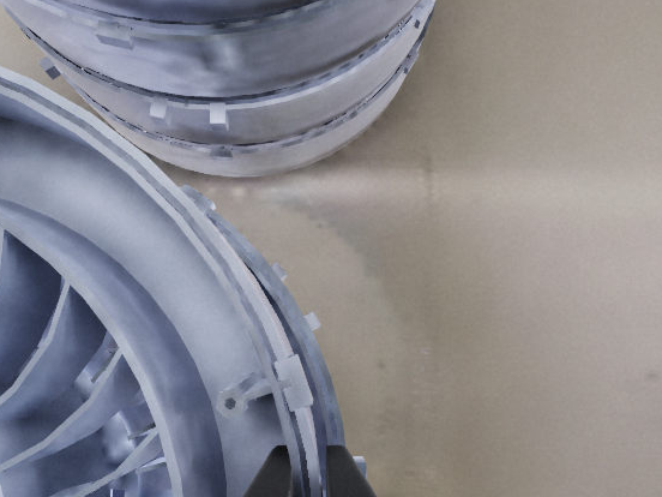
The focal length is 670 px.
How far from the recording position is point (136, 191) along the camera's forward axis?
131 mm

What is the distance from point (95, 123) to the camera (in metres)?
0.104

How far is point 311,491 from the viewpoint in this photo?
9.8 centimetres

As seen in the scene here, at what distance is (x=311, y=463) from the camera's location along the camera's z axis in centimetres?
9.8

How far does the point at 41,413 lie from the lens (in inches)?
4.76

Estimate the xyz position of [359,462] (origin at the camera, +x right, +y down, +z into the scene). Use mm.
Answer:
(6, 48, 147)

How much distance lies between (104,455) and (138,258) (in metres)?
0.048

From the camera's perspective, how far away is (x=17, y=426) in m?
0.110

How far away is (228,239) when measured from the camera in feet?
0.504

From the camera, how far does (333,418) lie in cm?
15.3

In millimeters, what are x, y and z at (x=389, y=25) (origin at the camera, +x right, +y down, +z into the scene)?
(17, -63, 196)

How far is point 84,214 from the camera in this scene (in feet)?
0.429

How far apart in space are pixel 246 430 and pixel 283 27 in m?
0.094

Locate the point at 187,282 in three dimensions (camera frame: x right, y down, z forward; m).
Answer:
(-0.028, 0.007, 0.129)
